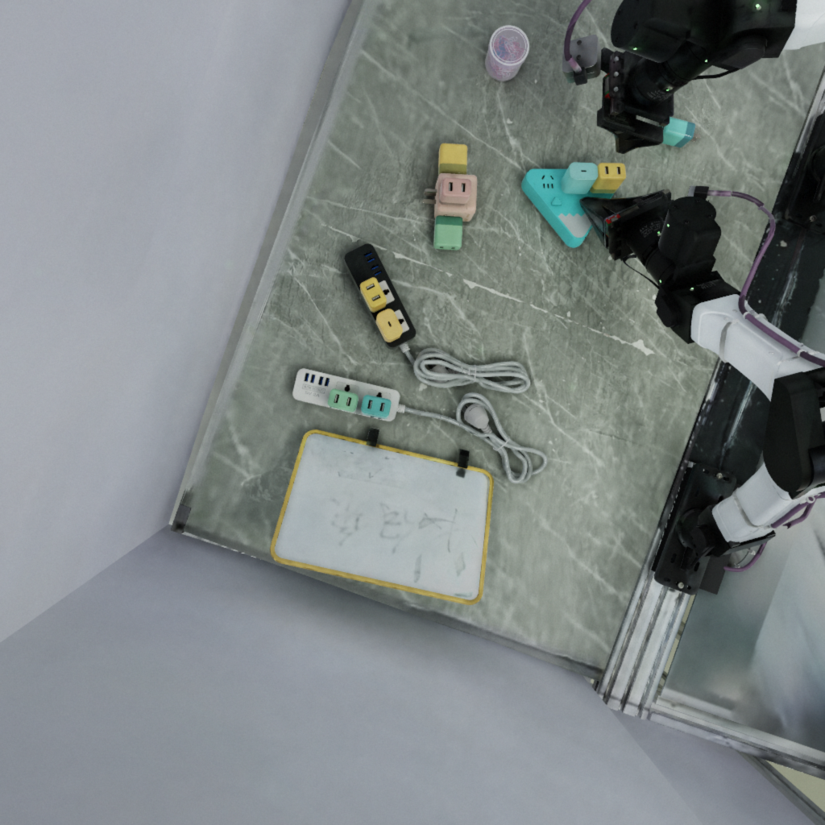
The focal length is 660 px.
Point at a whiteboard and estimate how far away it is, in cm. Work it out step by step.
Location: (354, 501)
Opposite edges: (287, 486), (488, 531)
Span in pixels = √((488 − 287)² + (531 − 486)²) = 206 px
Physical span ≈ 29.7 cm
Depth = focal length × physical span ÷ span in pixels = 660 × 29.7 ÷ 206 = 95.2 cm
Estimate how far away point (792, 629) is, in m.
1.079
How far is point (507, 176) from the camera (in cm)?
104.5
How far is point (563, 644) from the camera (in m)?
1.057
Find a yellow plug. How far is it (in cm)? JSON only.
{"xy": [611, 182], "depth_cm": 98.4}
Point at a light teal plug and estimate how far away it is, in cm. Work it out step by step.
Location: (586, 177)
Opposite edges: (562, 177), (596, 179)
Span in pixels = √((596 − 562)² + (179 − 177)²) = 34 px
Physical span ≈ 5.2 cm
Depth = focal length × physical span ÷ span in pixels = 660 × 5.2 ÷ 34 = 100.9 cm
